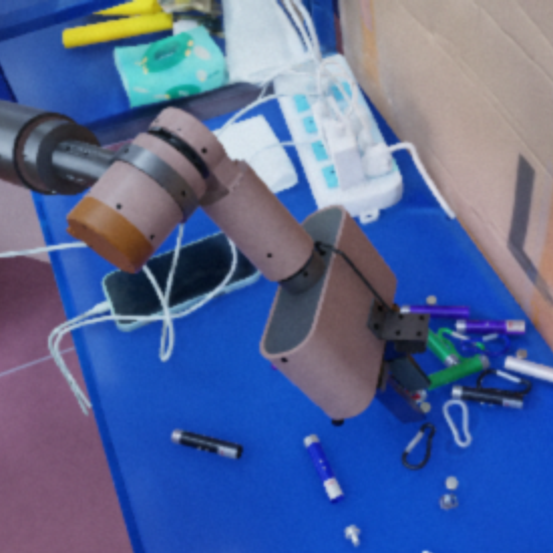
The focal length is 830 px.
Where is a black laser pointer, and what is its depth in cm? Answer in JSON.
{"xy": [218, 449], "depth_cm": 70.8}
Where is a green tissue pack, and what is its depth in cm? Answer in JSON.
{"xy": [175, 79], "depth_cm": 100.0}
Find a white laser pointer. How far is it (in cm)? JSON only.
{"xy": [527, 369], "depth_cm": 73.9}
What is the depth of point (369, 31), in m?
0.916
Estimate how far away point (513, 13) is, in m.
0.603
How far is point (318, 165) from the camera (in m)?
0.888
